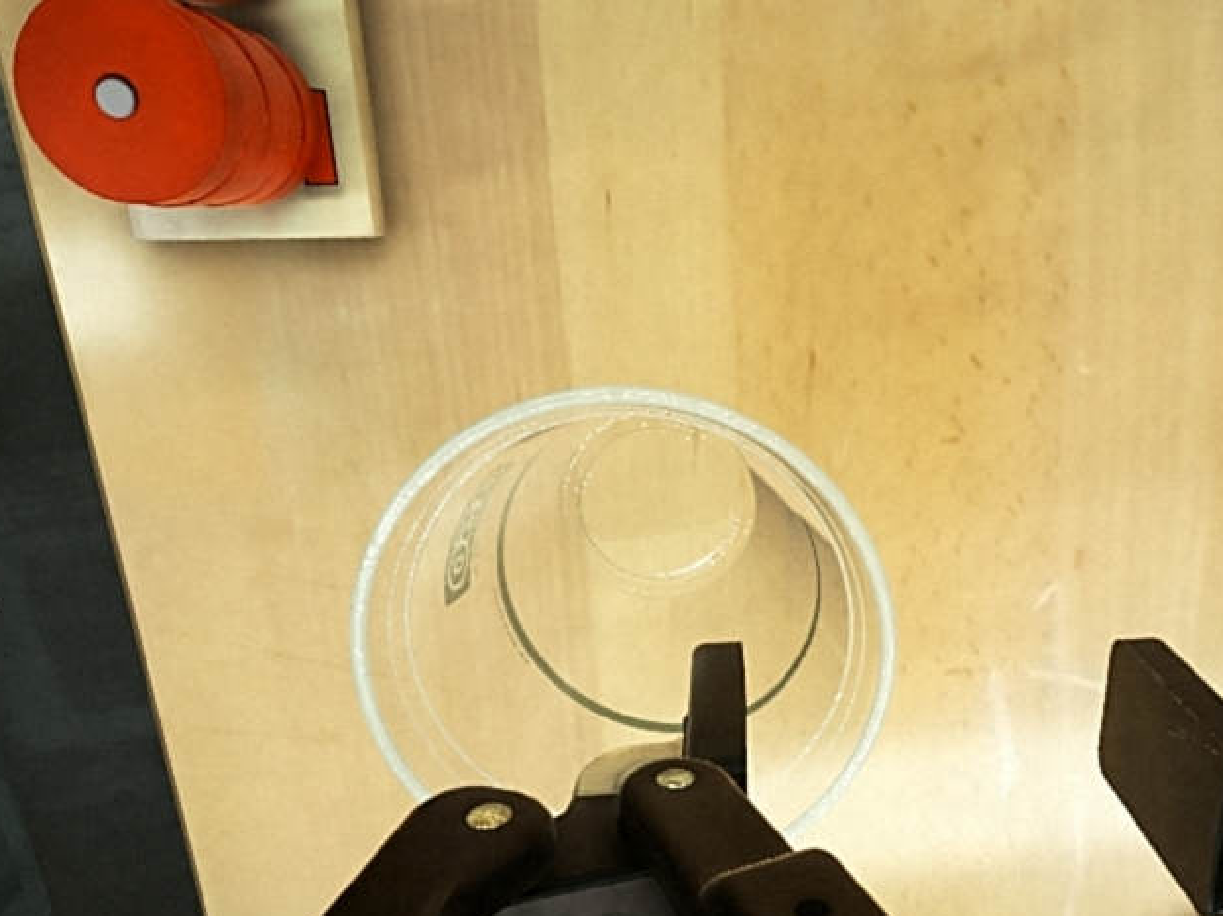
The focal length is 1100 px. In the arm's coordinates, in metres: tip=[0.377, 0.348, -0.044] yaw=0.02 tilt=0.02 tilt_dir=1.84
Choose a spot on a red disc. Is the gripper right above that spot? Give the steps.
Red disc: at (113, 30)
Where the gripper would land: (891, 624)
Offset right in the picture ≈ -0.136 m
Offset up in the picture ≈ 0.096 m
Picture right, in the arm's axes = (cos(yaw), sin(yaw)) = (cos(0.02), sin(0.02)) = (1.000, 0.020)
Picture up, in the arm's axes = (-sin(yaw), cos(yaw)) = (-0.020, 1.000)
Move = offset right × picture right + offset up × picture up = -0.136 × (1.000, 0.020) + 0.096 × (-0.020, 1.000) = (-0.138, 0.093) m
Goal = tip + move = (0.377, 0.348) + (-0.138, 0.093) = (0.239, 0.441) m
Distance to move = √((-0.138)² + 0.093²) = 0.166 m
Lined up (within 0.02 m)? 0.166 ≥ 0.02, so no
